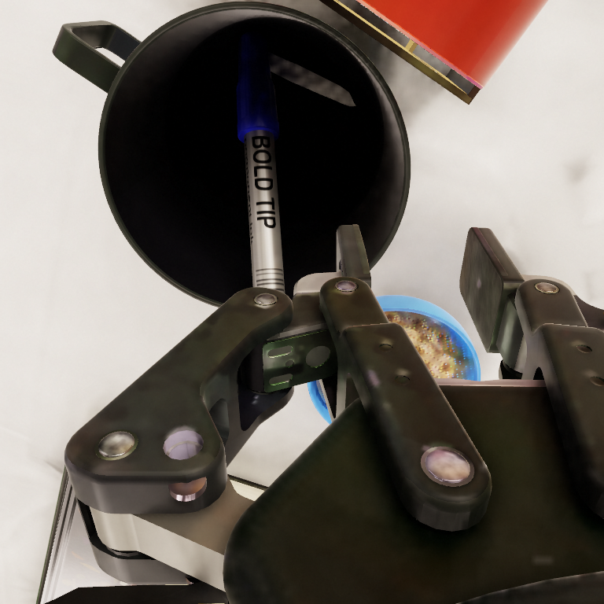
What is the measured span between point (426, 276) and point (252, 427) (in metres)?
0.226

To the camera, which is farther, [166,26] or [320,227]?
[320,227]

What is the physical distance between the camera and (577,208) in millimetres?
297

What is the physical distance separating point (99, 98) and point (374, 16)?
0.148 m

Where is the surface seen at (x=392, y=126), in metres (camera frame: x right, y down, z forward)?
(0.038, -0.075, 0.231)

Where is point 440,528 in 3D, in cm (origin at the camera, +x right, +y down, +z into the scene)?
(1.8, 2.9, 7.0)

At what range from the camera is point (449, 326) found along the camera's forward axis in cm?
29.6

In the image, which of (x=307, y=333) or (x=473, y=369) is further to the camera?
(x=473, y=369)

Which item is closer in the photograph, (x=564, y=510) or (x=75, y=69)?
(x=564, y=510)

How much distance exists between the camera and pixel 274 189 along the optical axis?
24.5 centimetres

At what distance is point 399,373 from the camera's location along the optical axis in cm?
9.0

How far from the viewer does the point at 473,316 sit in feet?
0.510

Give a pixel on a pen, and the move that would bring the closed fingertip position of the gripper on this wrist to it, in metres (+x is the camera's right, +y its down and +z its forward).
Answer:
(263, 138), offset (-0.050, -0.059, 0.077)

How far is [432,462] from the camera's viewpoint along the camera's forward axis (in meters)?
0.073

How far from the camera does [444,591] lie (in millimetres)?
64

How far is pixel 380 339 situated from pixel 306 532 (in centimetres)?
3.8

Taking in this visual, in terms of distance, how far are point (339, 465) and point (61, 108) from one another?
282mm

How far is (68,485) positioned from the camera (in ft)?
1.306
